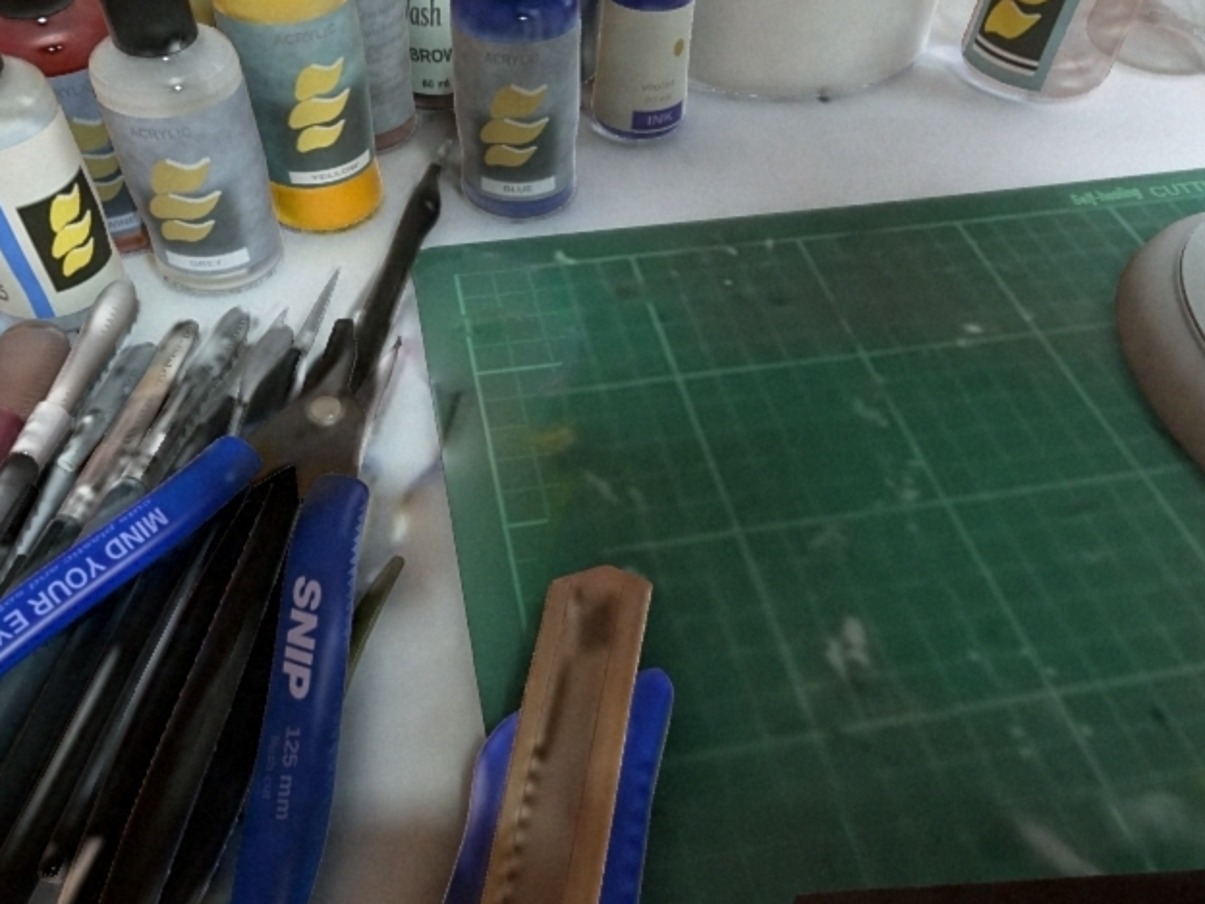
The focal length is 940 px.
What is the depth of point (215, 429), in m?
0.221
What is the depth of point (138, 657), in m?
0.185
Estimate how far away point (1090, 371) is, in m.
0.242
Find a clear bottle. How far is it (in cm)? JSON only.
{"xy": [1055, 45], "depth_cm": 30.8}
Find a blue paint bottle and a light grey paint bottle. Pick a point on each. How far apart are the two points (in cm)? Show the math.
Blue paint bottle: pixel (514, 101), depth ~ 25.0 cm
Light grey paint bottle: pixel (192, 174), depth ~ 22.8 cm
Difference across the image ~ 8.2 cm
Depth difference = 25.0 - 22.8 = 2.2 cm
Distance = sqrt(difference across the image**2 + depth difference**2) = sqrt(8.2**2 + 2.2**2) = 8.5 cm
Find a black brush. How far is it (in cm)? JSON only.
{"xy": [136, 887], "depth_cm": 15.1}
